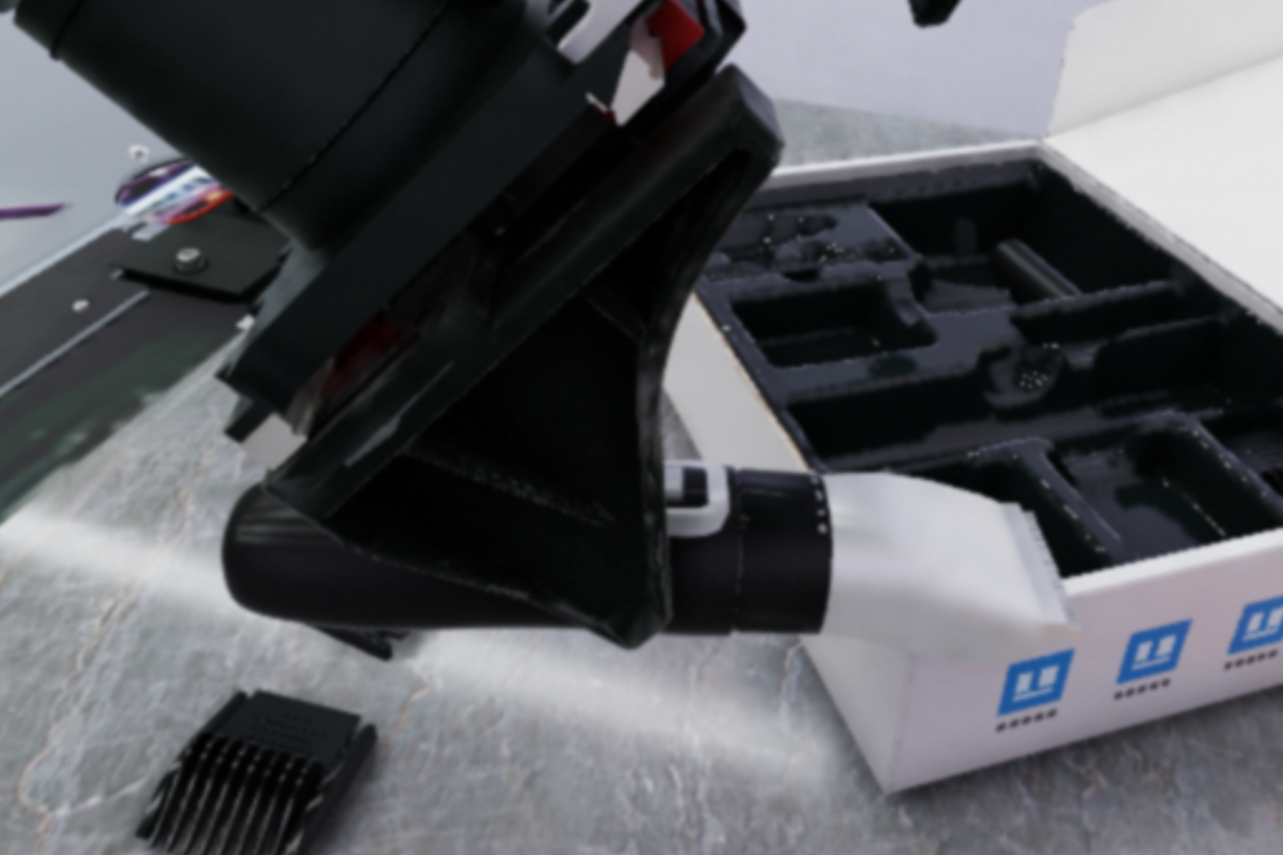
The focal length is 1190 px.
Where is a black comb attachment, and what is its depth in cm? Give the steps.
Position in the image: (247, 733)
Opposite edges: (187, 741), (324, 824)
Size in pixels = sqrt((324 - 187)^2 + (824 - 741)^2) = 160 px
True size ≈ 4.3 cm
Depth = focal length * true size / size in pixels = 1190 * 4.3 / 160 = 32.0 cm
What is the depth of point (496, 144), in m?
0.169
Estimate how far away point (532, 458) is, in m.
0.212
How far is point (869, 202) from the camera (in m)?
0.531
